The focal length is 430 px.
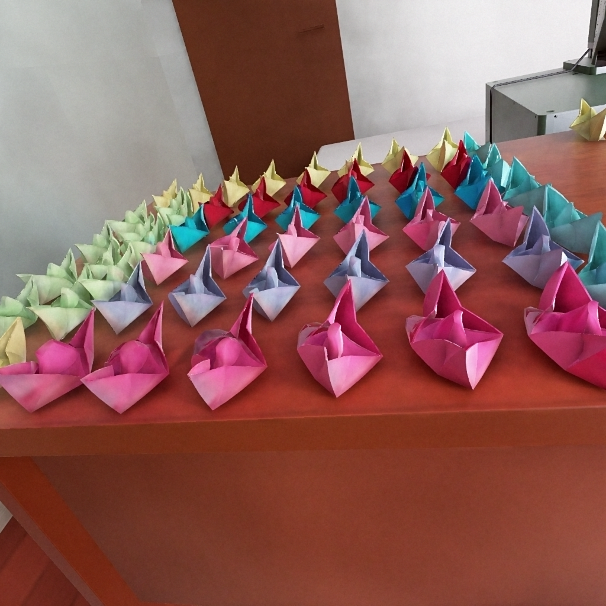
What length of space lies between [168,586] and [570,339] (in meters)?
0.461

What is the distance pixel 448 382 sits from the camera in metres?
0.218

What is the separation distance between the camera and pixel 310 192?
0.476m

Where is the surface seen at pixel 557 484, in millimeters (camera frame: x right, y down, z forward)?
(172, 122, 292)

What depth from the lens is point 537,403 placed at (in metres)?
0.195

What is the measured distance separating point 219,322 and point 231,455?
0.336ft

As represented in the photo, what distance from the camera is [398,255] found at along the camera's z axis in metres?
0.351

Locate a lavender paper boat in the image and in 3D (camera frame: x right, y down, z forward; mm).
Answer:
(359, 263), at (39, -27, 298)

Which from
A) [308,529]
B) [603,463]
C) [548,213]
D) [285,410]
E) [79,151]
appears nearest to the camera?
[285,410]

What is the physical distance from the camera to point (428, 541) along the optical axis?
34.8 centimetres

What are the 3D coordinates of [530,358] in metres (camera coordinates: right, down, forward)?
(0.116, 0.028, 0.220)

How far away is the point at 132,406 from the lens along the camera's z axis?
25.3cm

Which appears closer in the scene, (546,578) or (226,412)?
(226,412)

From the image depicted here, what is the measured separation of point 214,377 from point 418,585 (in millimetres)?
302

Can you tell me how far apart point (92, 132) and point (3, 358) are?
5.604ft

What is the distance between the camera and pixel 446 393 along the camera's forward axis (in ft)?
0.693

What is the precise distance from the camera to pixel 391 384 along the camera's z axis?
22.5cm

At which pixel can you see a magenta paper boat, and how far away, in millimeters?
(571, 336), 203 millimeters

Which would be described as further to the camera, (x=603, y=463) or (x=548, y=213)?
(x=548, y=213)
